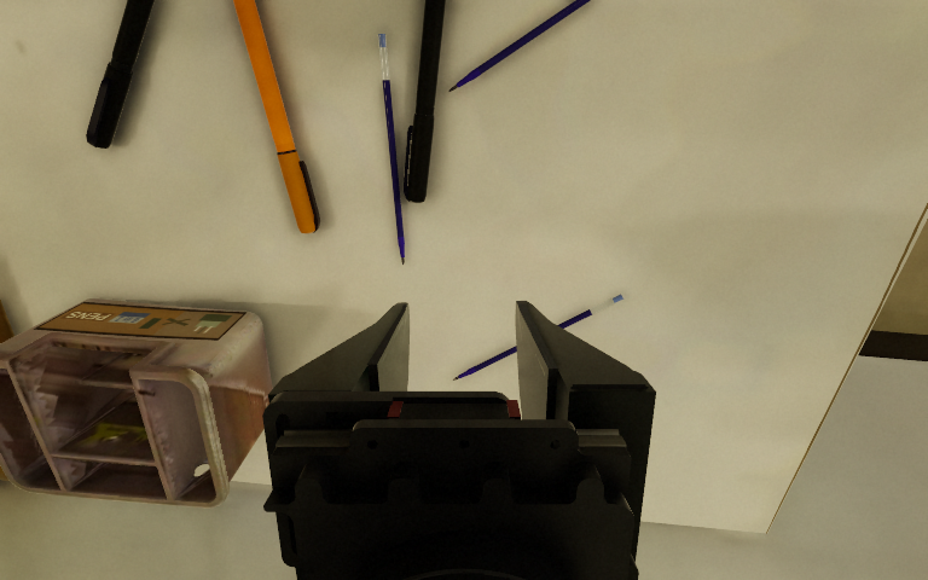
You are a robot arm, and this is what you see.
Please say if the plastic pen holder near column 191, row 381 is on the left or right of the tool. Reply in plain English.
Left!
Tell me how to nudge the arm so it's aiming right at the pen refill near column 382, row 51. Reply in plain English.
I'd say 44mm to the left and 125mm up.
Measure the sideways offset of the black cylinder near column 110, row 116 from the jaws. Reply in plain English.
My estimate is 203mm to the left.
